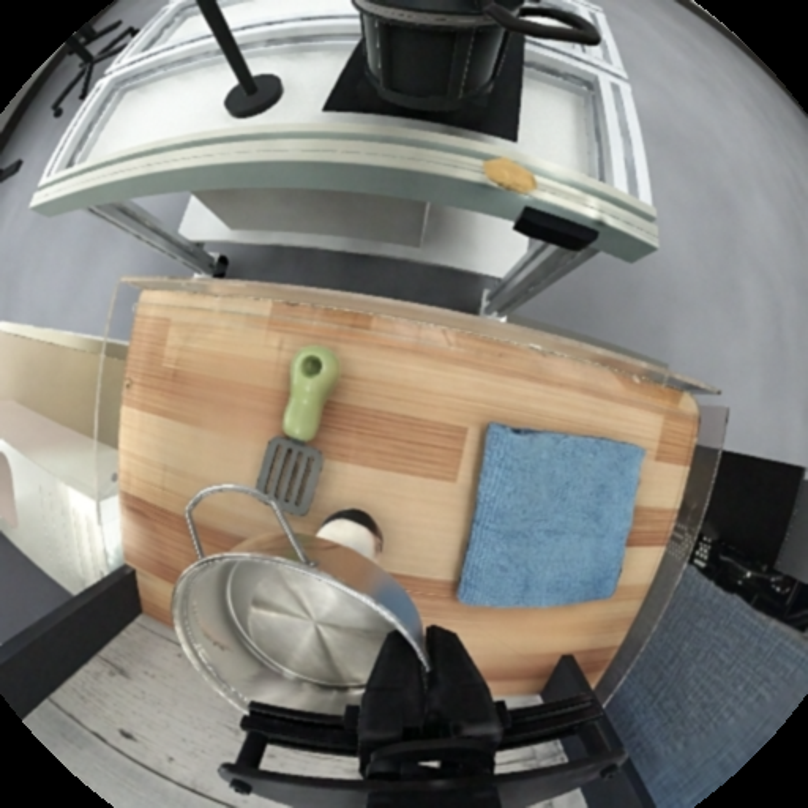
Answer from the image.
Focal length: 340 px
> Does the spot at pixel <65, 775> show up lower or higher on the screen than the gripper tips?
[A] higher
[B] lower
B
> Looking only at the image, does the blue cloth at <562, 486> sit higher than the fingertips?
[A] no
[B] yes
B
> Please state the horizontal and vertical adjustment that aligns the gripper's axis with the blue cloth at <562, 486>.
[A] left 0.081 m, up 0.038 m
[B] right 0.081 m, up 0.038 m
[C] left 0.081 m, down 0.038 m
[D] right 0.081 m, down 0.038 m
B
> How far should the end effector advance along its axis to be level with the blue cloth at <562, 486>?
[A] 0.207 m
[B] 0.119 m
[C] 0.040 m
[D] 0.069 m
D
